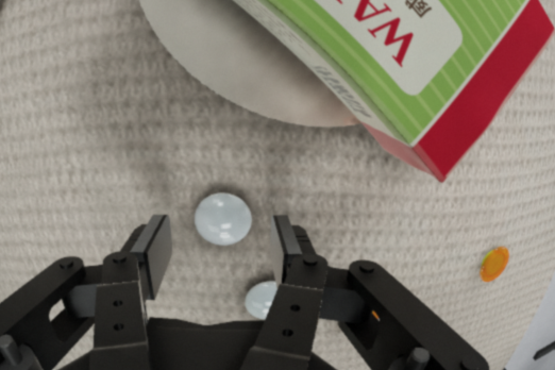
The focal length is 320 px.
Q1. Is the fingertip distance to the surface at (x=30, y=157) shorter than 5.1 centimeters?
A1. No

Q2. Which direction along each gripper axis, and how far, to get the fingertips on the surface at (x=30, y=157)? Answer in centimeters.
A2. 11.3 centimeters left, then 3.2 centimeters up, then 2.7 centimeters forward

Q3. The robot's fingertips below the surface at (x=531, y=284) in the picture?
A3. No

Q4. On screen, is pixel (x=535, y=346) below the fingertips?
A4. Yes

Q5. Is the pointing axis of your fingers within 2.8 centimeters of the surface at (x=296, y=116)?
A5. No

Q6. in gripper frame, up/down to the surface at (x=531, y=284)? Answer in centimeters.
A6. 8.5 centimeters down

